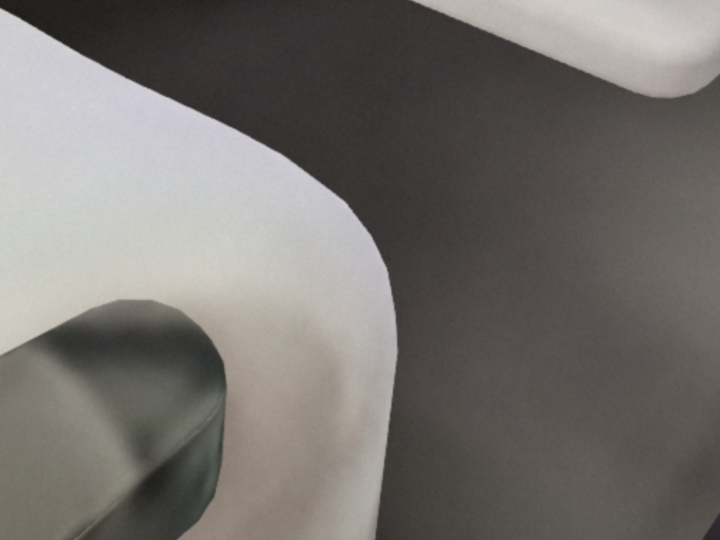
> From where this photo was taken, how far away is point <686, 397>?
approx. 411 millimeters
> Guess how far point <186, 536> is from the lens.
approx. 285 millimeters
> Report the depth value at point <0, 319>.
approx. 286 millimeters
> point <620, 45> further than 600 millimeters from cam
no
> Is point <376, 325> or point <602, 280> the nearer one?
point <376, 325>
> Could you estimate how far point <545, 140> is from the camera?
approx. 440 millimeters
